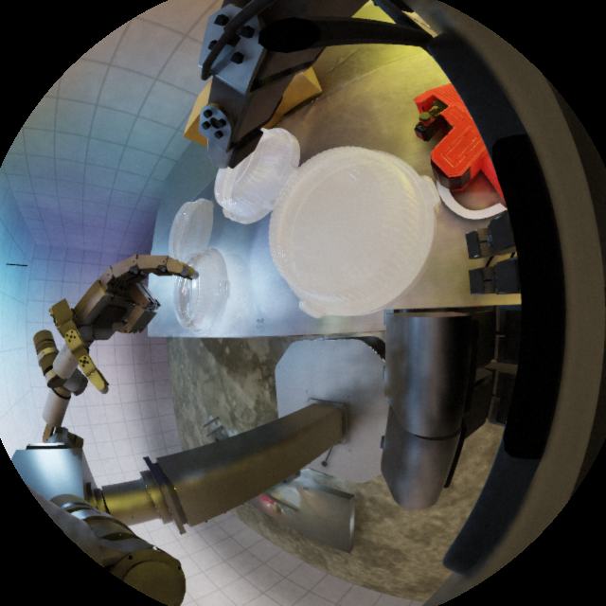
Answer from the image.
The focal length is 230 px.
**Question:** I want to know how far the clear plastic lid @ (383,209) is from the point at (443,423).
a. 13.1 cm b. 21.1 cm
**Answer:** b. 21.1 cm

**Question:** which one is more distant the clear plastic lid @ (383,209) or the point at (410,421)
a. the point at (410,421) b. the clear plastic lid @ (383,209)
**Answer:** b. the clear plastic lid @ (383,209)

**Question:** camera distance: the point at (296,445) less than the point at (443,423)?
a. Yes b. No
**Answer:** b. No

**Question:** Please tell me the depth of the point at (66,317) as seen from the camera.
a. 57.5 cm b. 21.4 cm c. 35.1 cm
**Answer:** b. 21.4 cm

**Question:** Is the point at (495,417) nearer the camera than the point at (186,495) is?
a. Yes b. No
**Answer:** a. Yes

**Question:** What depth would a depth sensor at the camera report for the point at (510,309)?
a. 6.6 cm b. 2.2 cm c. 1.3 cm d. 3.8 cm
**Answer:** a. 6.6 cm

